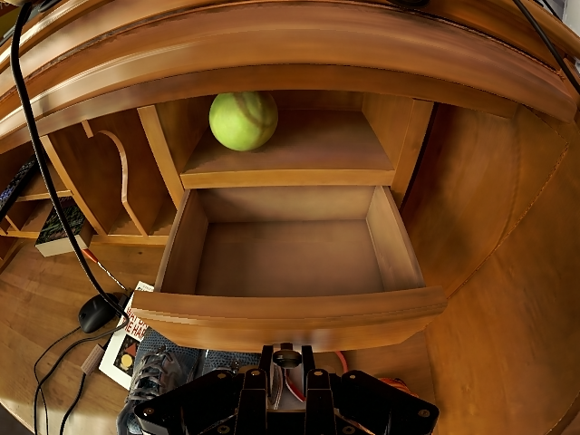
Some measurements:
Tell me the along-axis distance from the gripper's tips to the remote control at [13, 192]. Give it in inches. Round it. approximately 1 in
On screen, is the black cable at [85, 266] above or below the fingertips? above
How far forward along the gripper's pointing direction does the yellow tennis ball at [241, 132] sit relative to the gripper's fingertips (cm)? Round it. approximately 2 cm
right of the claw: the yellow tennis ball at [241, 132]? no
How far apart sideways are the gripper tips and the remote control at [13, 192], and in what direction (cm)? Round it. left 40 cm
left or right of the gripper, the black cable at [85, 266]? left
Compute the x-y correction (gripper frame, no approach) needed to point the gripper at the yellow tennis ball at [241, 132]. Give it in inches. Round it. left 1 in; up 7 in
